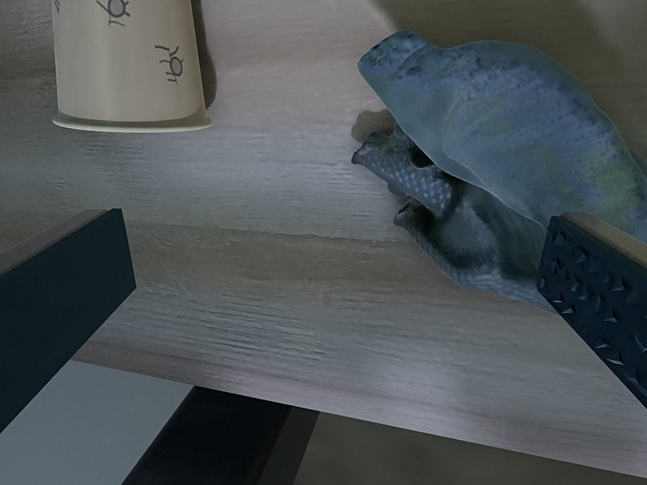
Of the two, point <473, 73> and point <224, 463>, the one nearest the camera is point <473, 73>.
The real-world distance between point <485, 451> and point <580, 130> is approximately 142.9 cm.
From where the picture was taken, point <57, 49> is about 18.0 cm away.
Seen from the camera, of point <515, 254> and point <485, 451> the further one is point <485, 451>.
